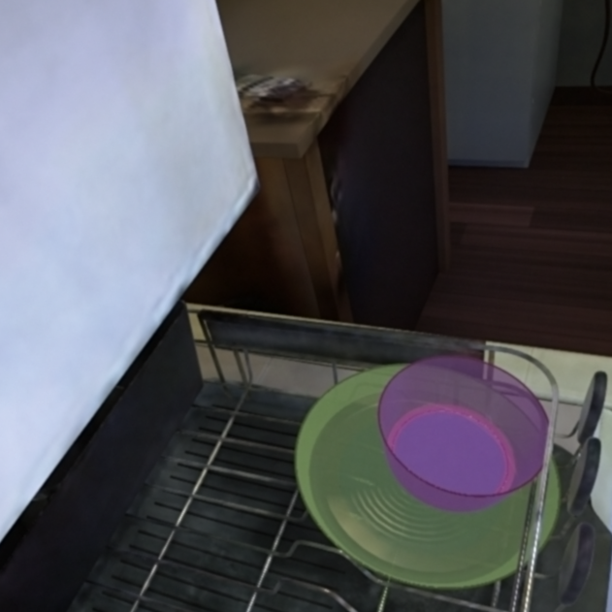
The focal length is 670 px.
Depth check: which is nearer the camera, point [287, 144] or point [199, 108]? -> Point [199, 108].
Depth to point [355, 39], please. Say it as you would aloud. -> Fifty-three inches.
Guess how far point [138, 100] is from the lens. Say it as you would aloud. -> Nine inches.
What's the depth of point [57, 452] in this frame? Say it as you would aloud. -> Eight inches.
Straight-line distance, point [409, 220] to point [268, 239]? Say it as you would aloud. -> Twenty-five inches.
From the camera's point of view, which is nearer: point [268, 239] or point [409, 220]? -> Point [268, 239].
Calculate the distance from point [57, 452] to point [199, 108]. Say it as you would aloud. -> Five inches.
